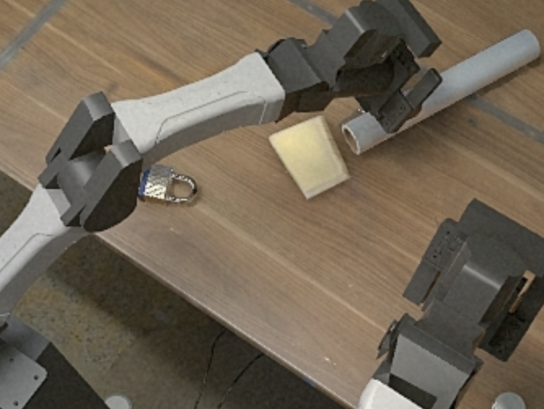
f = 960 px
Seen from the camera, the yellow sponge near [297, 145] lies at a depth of one hundred thirty-four centimetres.
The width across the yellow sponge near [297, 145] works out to eight centimetres.
